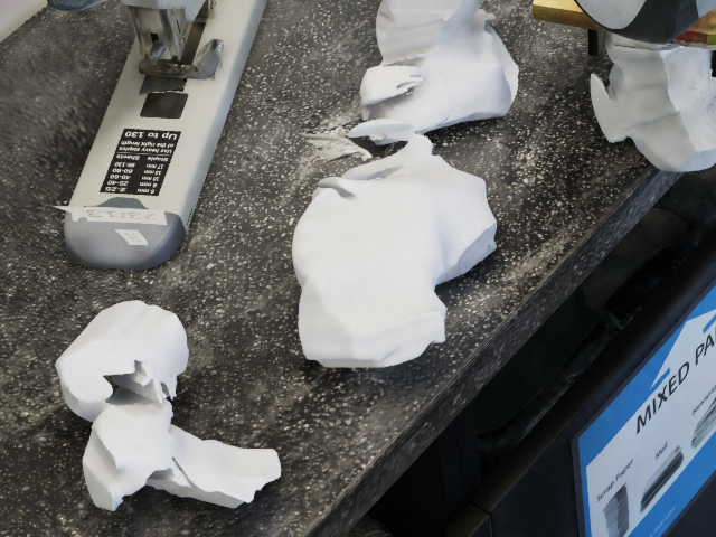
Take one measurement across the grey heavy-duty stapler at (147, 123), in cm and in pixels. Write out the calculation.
Real size ≈ 8.4 cm
Edge pixels: (106, 110), (215, 146)
Size in the image = sqrt((215 - 106)^2 + (146 - 110)^2) = 115 px
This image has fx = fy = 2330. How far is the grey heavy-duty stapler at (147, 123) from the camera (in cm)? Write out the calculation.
Distance from the camera = focal length * real size / size in the image = 2330 * 8.4 / 115 = 170.2 cm
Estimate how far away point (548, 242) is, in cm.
152.4
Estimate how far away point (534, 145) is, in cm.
158.8
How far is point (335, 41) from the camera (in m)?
1.68
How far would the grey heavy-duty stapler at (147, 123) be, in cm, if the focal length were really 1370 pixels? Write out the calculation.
Distance from the camera = focal length * real size / size in the image = 1370 * 8.4 / 115 = 100.1 cm
